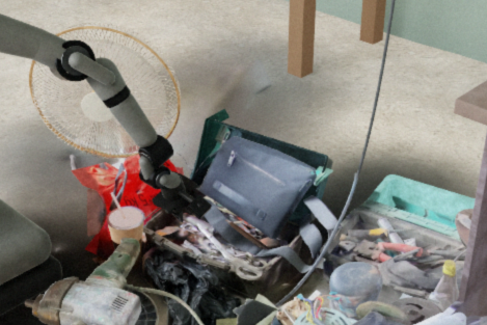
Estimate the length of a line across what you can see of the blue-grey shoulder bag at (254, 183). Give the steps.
Actual size ≈ 19.0 cm
Edges: (236, 214), (275, 149)
Apparent size = √((275 - 236)² + (214 - 149)²) = 76 px
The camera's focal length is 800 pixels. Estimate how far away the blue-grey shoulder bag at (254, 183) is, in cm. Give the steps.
Depth = focal length × actual size / apparent size = 800 × 19.0 / 76 = 200.0 cm
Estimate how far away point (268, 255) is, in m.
1.940
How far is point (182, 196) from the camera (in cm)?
190.9
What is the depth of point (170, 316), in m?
1.760
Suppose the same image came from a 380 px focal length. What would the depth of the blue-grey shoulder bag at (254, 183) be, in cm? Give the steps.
Depth = focal length × actual size / apparent size = 380 × 19.0 / 76 = 95.0 cm
